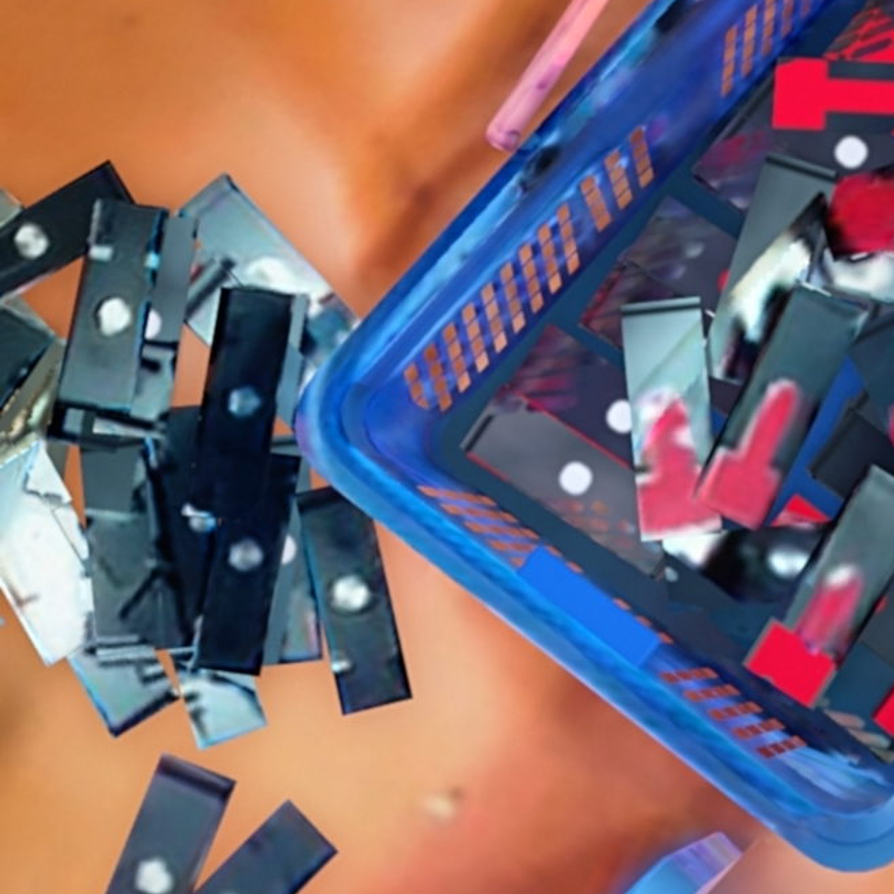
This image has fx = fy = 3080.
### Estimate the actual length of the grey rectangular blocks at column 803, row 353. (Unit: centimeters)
6.5

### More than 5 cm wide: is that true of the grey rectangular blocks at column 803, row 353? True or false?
false

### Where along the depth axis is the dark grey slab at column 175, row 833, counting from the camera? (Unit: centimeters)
82.6

